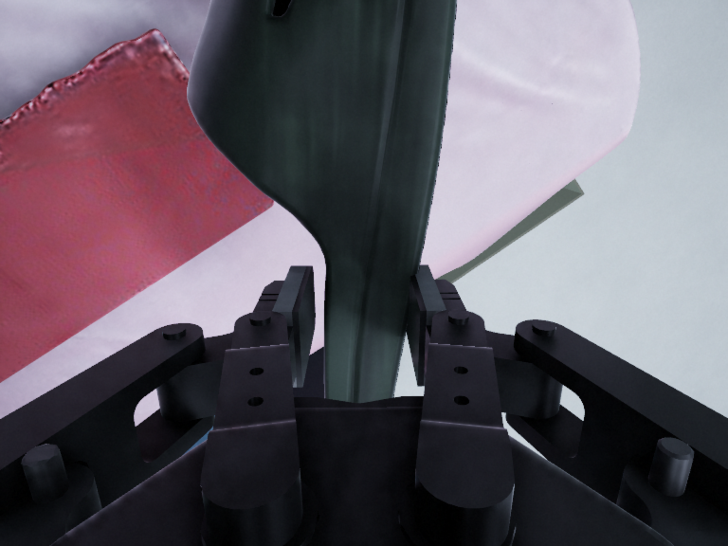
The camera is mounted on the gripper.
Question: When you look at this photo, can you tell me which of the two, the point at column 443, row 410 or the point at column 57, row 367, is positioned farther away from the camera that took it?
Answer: the point at column 57, row 367

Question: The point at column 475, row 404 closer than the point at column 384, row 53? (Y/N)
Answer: Y

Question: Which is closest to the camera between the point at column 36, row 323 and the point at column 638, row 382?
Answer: the point at column 638, row 382

